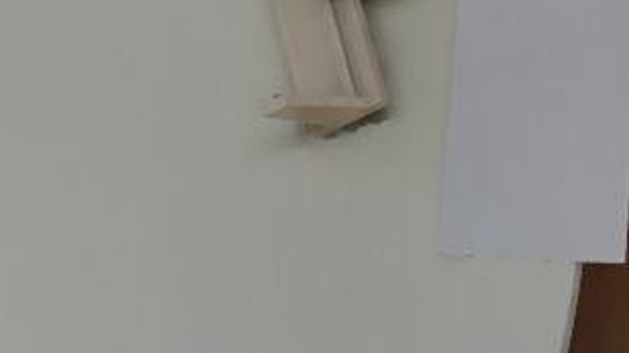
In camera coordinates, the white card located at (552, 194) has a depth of 1.65m.
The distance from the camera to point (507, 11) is 1.68m.
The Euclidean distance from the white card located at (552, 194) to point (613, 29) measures 0.09m.
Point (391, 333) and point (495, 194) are 0.08m apart.
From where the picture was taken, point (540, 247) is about 1.64m away.
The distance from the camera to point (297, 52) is 1.68m.
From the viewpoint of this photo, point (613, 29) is 1.67m away.
